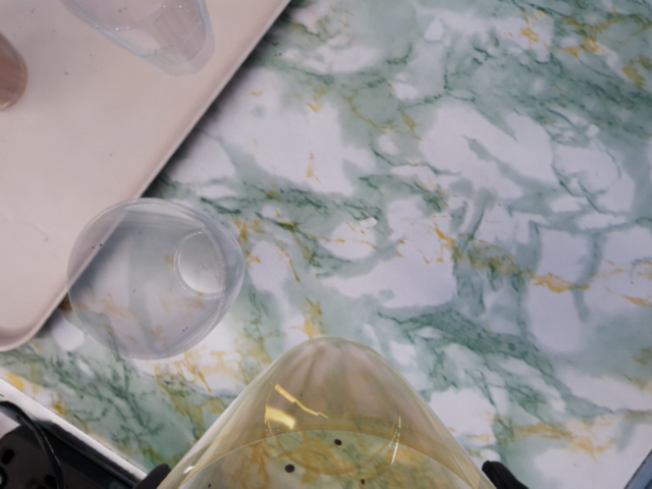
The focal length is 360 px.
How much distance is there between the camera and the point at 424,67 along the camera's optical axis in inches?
9.29

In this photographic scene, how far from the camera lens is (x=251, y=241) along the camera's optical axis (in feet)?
0.793

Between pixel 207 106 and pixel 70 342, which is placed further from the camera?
pixel 70 342

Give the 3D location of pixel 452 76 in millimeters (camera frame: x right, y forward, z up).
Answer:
(82, 236, 109)

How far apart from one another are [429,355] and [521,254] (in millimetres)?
90

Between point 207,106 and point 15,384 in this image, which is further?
point 15,384

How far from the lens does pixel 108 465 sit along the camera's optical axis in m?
0.248

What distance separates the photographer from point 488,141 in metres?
0.237

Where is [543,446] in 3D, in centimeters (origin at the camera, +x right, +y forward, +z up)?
(14.5, 24.2, -13.5)

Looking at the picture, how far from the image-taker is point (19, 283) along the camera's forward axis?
0.795 ft

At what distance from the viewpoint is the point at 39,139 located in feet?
0.784

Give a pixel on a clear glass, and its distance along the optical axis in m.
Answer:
(172, 288), 0.235 m

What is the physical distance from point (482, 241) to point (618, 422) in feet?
0.493

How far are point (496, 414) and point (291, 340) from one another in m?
0.145

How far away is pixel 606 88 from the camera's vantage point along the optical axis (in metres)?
0.234

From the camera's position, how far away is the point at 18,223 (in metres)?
0.241

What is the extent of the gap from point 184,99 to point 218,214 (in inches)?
3.04
